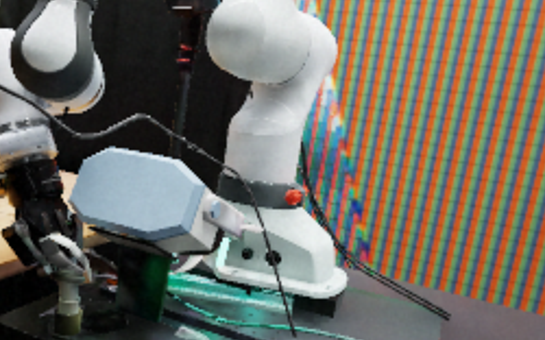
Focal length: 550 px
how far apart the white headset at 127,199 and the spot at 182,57 73.4 cm
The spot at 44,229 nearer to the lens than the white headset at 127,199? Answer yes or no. No
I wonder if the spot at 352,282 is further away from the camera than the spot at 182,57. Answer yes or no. No
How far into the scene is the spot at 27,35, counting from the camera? 61.6 cm
